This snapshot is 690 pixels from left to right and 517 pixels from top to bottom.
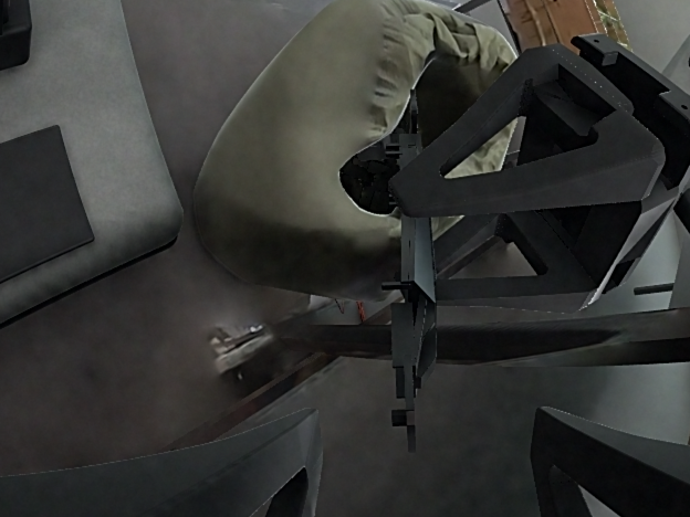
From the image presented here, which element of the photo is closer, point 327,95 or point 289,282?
point 327,95

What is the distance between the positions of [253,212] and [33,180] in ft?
0.901

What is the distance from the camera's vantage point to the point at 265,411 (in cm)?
80.3

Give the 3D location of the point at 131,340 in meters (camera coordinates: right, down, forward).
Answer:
(-0.353, 0.138, 0.666)

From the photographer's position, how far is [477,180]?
0.121 m

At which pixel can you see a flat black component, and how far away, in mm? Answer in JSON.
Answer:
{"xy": [414, 267], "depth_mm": 115}

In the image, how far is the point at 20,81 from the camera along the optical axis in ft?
1.370

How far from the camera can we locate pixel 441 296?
0.164m

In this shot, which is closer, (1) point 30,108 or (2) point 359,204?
(1) point 30,108

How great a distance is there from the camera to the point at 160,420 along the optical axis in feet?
2.219

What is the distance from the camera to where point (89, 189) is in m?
0.477

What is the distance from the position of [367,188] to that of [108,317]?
461 millimetres

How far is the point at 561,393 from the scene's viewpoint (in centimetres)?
156.4

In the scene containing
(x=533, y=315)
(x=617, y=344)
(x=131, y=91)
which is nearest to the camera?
(x=617, y=344)

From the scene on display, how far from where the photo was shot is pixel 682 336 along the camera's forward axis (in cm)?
29.2

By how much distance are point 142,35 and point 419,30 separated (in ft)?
1.779

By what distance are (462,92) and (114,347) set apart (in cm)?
67.4

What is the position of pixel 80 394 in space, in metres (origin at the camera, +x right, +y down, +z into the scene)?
(-0.423, 0.219, 0.598)
